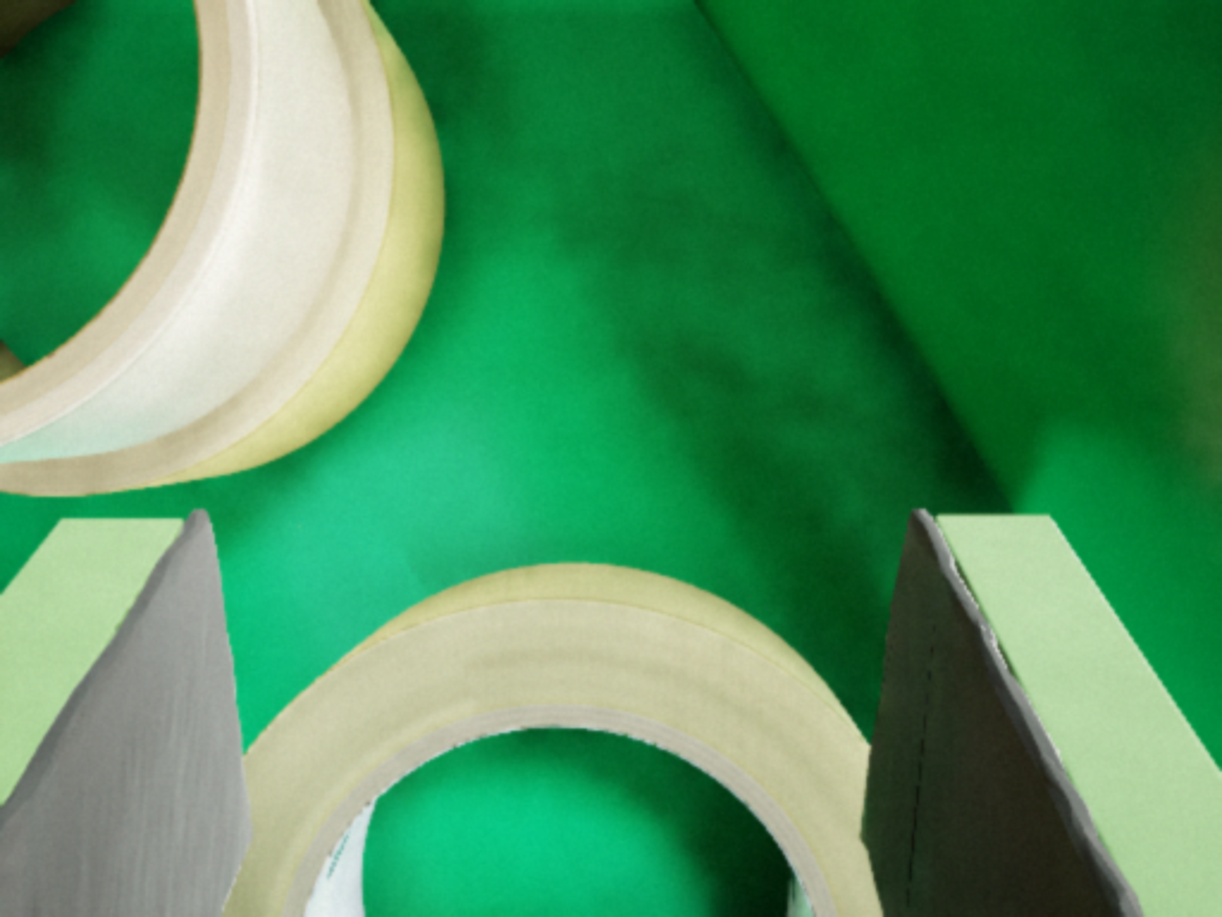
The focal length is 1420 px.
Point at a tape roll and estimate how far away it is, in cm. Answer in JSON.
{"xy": [153, 342], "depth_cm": 15.1}
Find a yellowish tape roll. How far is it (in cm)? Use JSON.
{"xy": [227, 438], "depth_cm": 20.0}
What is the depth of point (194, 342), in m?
0.162
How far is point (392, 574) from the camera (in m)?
0.251
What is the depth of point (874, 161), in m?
0.207
